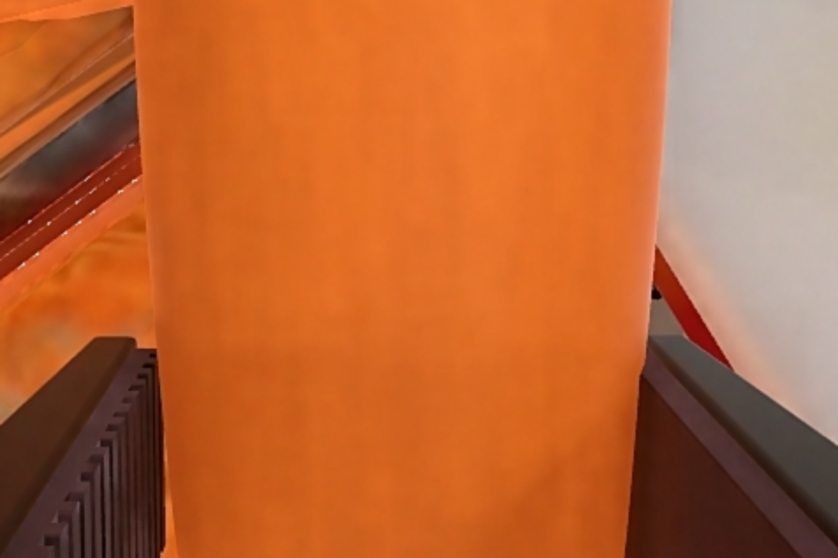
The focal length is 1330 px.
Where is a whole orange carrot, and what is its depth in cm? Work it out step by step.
Location: (358, 449)
Edges: (142, 165), (661, 165)
Span in pixels = 661 - 142 = 519 px
Physical span ≈ 4.8 cm
Depth = focal length × physical span / span in pixels = 1330 × 4.8 / 519 = 12.3 cm
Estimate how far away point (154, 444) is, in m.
0.133
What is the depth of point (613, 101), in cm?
11.6
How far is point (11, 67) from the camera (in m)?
0.404
